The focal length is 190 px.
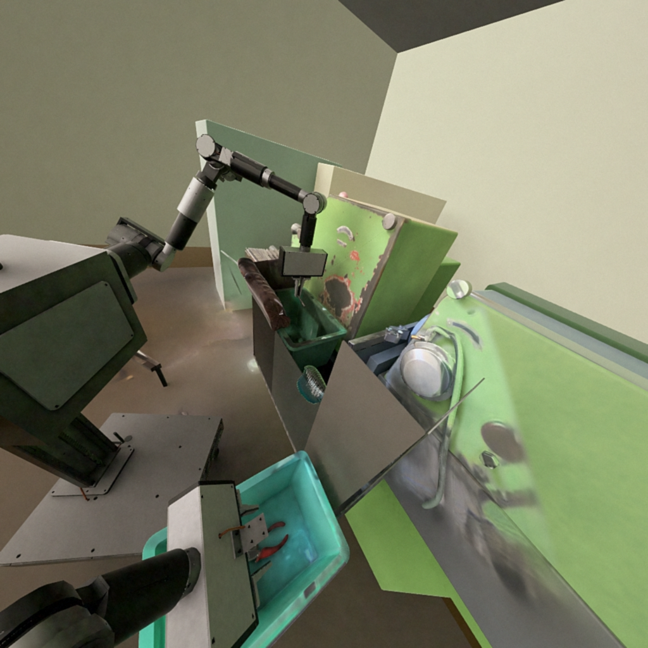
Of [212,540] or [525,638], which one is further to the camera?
[525,638]

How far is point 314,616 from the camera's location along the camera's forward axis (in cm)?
87.9

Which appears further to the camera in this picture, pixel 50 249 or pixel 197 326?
pixel 197 326

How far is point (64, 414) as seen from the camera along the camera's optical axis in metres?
0.393

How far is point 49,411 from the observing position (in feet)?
1.200

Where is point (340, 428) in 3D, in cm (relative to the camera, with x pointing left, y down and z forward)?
(-3.5, 21.7, 40.3)

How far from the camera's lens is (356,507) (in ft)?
3.388

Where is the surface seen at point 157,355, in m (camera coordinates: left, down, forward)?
(1.491, 0.286, 1.731)

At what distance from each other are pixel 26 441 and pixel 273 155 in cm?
218.2

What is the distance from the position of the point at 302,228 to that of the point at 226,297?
2.031 metres

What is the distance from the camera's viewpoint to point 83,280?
0.397 metres

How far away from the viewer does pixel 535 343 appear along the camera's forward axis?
13.88 inches

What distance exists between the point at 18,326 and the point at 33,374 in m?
0.087

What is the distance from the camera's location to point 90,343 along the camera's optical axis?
1.388ft

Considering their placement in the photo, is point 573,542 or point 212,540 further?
point 573,542

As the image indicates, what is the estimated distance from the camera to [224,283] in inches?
85.81

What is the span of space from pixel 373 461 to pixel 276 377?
50.1 cm
